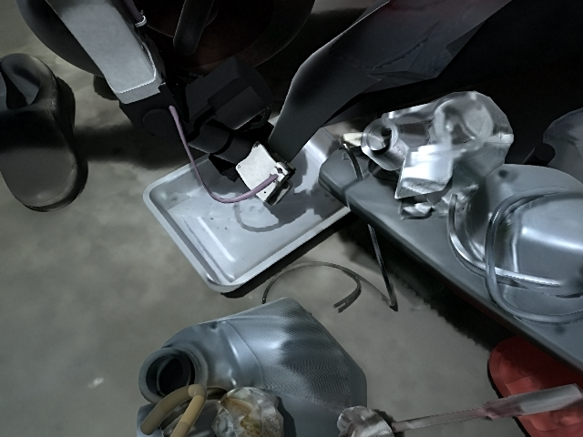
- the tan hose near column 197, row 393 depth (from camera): 14.8 inches
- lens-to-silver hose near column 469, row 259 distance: 15.6 inches
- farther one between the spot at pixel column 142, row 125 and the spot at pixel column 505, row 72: the spot at pixel column 505, row 72
